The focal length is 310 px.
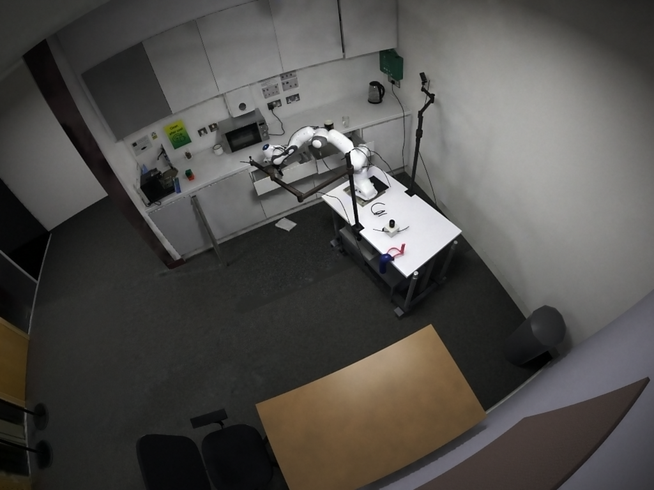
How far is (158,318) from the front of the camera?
2.88 metres

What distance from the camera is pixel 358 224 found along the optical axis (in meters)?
2.28

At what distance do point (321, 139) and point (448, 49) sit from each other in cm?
132.2

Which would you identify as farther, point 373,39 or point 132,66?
point 373,39

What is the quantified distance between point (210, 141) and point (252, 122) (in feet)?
1.92

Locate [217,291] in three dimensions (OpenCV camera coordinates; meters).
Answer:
(-1.120, 0.473, 3.007)

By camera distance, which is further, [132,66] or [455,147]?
[455,147]

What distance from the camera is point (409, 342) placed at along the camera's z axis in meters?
1.79

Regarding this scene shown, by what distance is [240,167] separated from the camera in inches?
106.48

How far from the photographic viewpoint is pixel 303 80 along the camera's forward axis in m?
2.86

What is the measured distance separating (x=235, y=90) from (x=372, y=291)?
226.6cm

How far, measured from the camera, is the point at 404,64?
8.813 ft

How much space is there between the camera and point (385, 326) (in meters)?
2.61

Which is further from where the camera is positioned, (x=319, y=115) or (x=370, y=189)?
(x=319, y=115)

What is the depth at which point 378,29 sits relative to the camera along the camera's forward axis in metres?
2.40

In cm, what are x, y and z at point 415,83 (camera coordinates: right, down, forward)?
(87.4, -159.9, 268.5)

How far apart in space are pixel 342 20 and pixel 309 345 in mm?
2878

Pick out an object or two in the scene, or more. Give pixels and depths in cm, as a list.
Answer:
- wall cabinet door [131,111]: 208.3 cm
- base cabinet door [239,205]: 302.6 cm
- grey microwave [235,127]: 267.2 cm
